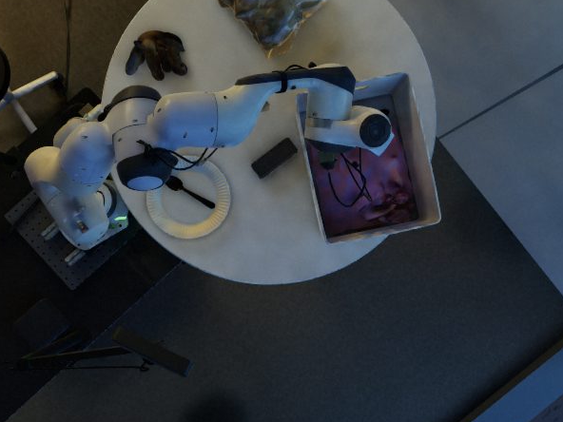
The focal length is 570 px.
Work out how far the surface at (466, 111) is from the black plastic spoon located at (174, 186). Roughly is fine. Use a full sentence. The segment joining the surface at (466, 111) and the black plastic spoon located at (174, 186) has a length of 1.3 m.
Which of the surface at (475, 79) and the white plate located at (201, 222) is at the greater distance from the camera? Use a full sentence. Comparing how far the surface at (475, 79) and the white plate located at (201, 222) are from the camera, the farther is the surface at (475, 79).
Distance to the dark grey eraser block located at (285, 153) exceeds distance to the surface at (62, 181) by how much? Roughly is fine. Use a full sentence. Taking the surface at (62, 181) as the reference, the dark grey eraser block located at (285, 153) is farther away by 0.3 m.
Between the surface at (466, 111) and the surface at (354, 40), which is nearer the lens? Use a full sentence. In the comparison between the surface at (354, 40) and the surface at (466, 111), the closer to the camera is the surface at (354, 40).
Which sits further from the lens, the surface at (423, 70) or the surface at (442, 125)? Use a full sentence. Seen from the camera, of the surface at (442, 125) and the surface at (423, 70) the further one is the surface at (442, 125).
